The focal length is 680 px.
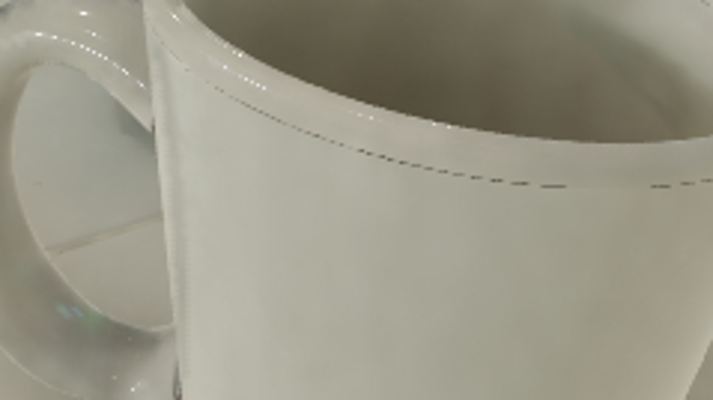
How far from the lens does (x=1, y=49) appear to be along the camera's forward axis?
0.10 m

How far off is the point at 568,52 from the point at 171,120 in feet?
0.26

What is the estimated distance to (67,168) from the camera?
0.22m

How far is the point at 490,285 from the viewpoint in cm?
6.0

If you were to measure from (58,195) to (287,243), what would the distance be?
0.16 meters

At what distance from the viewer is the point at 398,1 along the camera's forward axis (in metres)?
0.12

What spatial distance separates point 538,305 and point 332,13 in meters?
0.08

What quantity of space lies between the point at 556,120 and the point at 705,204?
0.08m

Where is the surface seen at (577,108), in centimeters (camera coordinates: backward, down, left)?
(-12.7, -1.8, -4.3)

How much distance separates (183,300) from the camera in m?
0.09

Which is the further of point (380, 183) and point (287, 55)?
point (287, 55)

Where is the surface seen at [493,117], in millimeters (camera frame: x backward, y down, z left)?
(-138, -17, -29)

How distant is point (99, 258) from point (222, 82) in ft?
0.46

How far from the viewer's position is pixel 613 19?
11.4cm

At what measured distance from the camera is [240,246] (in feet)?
0.23

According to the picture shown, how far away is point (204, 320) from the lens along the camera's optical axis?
0.08 metres

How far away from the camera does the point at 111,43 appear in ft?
0.30

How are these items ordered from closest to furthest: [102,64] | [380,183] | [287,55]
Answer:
[380,183] < [102,64] < [287,55]

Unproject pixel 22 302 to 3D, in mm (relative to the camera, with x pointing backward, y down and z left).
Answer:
(-129, 15, 52)

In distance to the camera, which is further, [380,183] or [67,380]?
[67,380]

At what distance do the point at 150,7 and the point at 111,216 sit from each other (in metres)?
0.14

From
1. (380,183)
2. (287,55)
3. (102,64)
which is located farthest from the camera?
(287,55)

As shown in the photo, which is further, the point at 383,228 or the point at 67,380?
the point at 67,380
